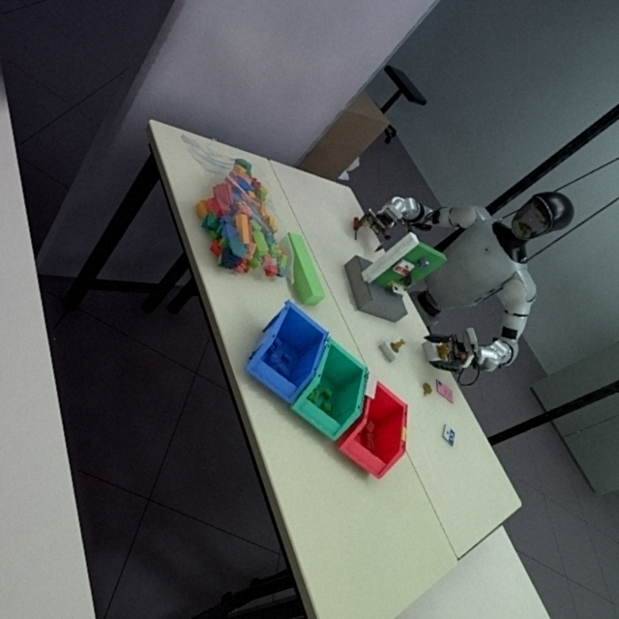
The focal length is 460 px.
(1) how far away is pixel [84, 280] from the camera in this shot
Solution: 1.42m
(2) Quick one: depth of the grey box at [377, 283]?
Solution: 1.25m
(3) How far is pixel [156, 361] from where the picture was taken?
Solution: 1.63m
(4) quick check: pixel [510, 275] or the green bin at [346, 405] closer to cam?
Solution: the green bin at [346, 405]
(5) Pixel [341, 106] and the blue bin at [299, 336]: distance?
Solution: 0.81m
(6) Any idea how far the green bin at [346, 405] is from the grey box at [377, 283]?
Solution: 0.46m
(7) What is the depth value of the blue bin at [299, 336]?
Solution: 0.93m
